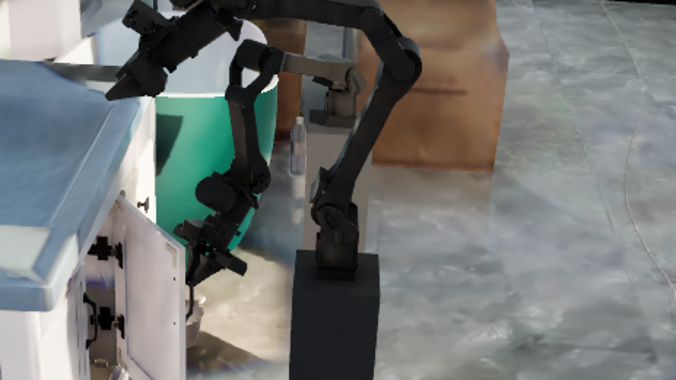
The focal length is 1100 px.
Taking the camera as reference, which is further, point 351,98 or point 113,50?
point 113,50

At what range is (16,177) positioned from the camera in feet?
7.80

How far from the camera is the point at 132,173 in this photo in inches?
95.30

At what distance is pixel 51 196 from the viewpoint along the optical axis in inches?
89.75

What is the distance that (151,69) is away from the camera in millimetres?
1561

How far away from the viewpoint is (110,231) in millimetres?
2376

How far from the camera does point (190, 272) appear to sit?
7.228ft

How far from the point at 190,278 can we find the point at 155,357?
256mm

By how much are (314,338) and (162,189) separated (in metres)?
1.33

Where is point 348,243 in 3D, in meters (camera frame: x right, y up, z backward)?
(0.016, -0.085, -1.752)

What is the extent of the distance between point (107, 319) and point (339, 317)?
0.87 meters

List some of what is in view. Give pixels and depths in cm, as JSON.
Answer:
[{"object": "clear plastic bottle", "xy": [301, 146], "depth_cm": 395.3}]

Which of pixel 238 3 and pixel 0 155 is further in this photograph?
pixel 0 155

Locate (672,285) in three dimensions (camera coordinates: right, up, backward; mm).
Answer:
(1037, -297, -3404)

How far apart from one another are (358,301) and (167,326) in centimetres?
65.6

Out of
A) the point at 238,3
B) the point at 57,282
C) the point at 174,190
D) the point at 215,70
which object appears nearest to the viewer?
the point at 238,3

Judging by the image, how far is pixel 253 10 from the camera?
5.199ft

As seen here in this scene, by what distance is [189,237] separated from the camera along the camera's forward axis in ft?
7.02
